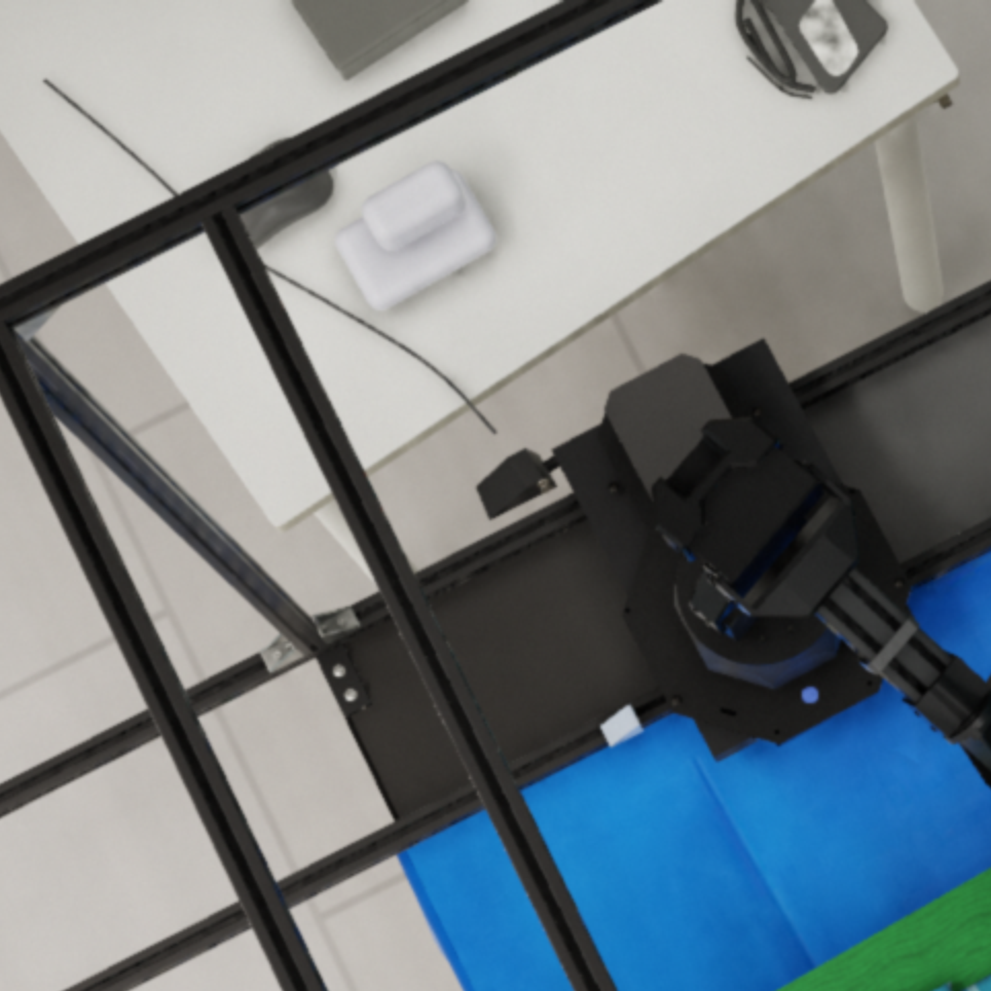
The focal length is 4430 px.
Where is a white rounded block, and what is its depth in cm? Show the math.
Position in the image: (399, 223)
Edge pixels: (349, 269), (474, 197)
Apparent span = sqrt((474 - 349)**2 + (269 - 197)**2) = 144 px
Actual span ~ 11.2 cm
Depth = focal length * actual span / apparent span = 4430 * 11.2 / 144 = 344.6 cm
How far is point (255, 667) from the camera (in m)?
3.41
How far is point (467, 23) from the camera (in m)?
3.50
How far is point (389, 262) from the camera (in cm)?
344.4
